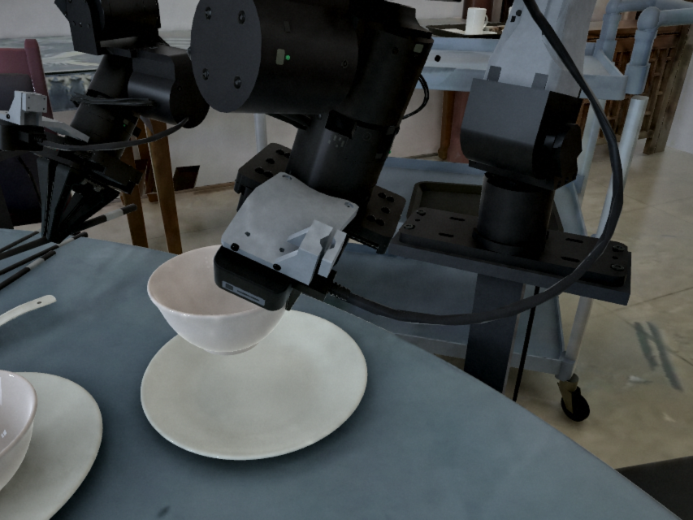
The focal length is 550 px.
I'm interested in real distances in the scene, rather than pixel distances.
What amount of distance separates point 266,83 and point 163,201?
1.811m

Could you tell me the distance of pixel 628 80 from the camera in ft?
3.592

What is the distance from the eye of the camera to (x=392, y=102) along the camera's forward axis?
0.992ft

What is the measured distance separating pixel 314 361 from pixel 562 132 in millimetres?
274

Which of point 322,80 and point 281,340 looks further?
point 281,340

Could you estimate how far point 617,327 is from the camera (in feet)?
6.029

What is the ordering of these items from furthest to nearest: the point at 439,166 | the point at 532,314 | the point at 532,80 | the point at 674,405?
1. the point at 439,166
2. the point at 674,405
3. the point at 532,314
4. the point at 532,80

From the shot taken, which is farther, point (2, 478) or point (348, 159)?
point (2, 478)

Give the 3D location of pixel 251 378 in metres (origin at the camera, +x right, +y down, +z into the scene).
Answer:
(-0.081, 0.100, 0.467)

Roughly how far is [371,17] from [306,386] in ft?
0.967

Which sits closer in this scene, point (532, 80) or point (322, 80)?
point (322, 80)

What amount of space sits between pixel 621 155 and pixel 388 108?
1.034 metres

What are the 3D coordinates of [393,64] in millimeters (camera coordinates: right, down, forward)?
(24, -101, 288)

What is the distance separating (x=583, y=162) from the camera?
162.3 centimetres

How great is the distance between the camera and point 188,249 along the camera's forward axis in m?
2.286

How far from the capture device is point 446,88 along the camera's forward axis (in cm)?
118.4

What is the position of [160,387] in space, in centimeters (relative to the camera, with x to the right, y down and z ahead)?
(-15.0, 10.3, 44.1)

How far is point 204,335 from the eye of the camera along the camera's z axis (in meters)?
0.380

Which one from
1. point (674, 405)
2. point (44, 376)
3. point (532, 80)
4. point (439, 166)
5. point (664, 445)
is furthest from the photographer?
point (439, 166)

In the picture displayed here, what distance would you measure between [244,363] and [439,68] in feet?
2.927

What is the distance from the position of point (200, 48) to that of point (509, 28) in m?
0.267

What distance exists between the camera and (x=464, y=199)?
5.133 feet

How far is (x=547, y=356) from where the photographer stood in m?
1.489
